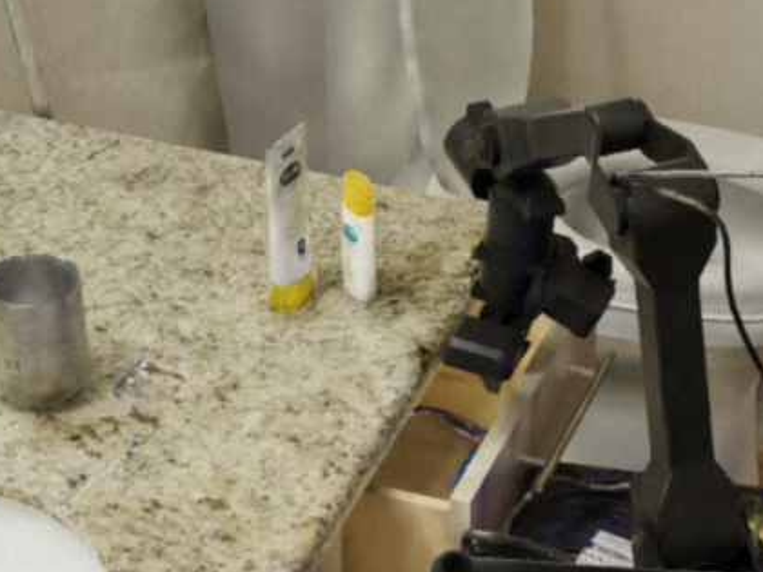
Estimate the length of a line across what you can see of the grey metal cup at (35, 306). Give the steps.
Actual size ~ 12.8 cm
Edges: (33, 252), (41, 404)
Apparent size = sqrt((41 - 33)**2 + (404 - 252)**2) = 152 px
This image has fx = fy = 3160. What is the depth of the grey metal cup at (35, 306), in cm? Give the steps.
Depth = focal length * actual size / apparent size = 3160 * 12.8 / 152 = 266.1 cm
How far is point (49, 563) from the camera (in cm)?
257.5
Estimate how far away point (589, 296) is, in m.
2.635
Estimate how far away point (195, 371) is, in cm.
268.7
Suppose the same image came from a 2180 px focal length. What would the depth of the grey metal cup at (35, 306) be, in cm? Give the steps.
Depth = focal length * actual size / apparent size = 2180 * 12.8 / 152 = 183.6 cm
